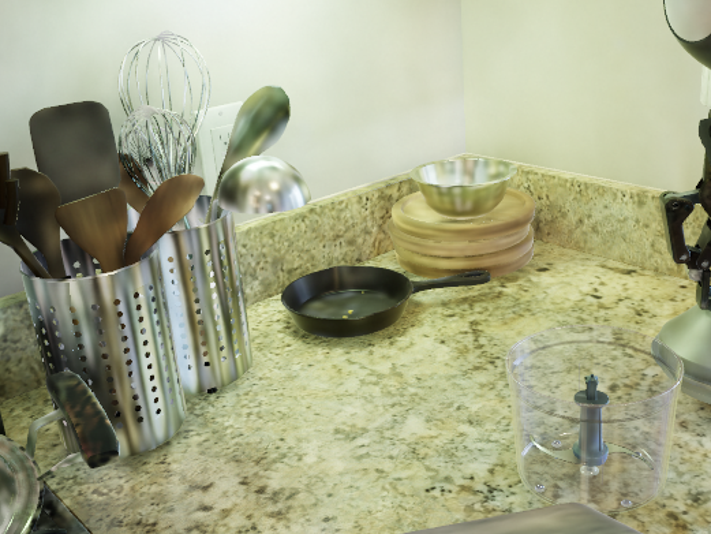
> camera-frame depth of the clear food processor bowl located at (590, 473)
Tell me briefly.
Its depth is about 647 millimetres.
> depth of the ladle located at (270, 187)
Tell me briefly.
Its depth is about 779 millimetres.
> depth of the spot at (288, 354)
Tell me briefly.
Its depth is about 967 millimetres.
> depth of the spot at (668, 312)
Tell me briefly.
Its depth is about 989 millimetres.
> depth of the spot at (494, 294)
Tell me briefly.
Its depth is about 1074 millimetres.
